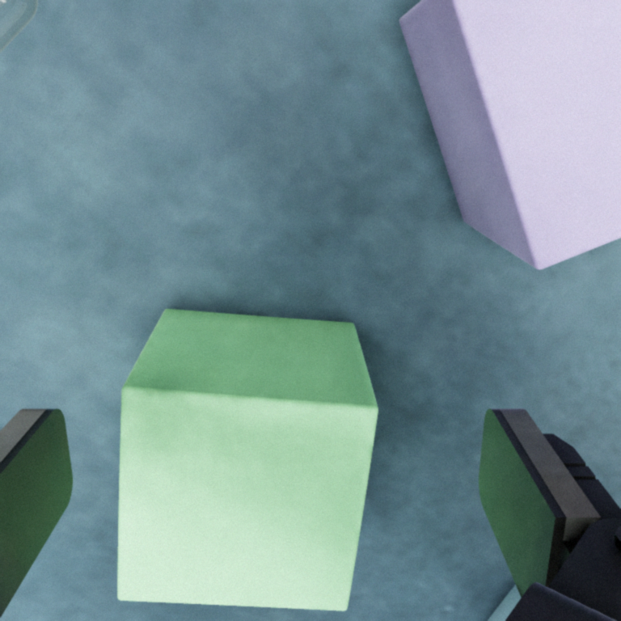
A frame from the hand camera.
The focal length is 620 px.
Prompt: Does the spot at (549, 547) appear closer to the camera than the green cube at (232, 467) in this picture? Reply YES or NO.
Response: YES

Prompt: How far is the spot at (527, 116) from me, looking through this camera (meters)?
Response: 0.140 m from the camera.

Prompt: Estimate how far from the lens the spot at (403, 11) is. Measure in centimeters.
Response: I'd say 19.6 cm.

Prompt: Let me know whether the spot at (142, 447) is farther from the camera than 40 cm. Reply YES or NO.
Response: NO

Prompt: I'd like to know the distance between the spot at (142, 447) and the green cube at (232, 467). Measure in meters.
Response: I get 0.025 m.

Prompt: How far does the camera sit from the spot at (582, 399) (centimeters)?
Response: The camera is 24.5 cm from the spot at (582, 399).

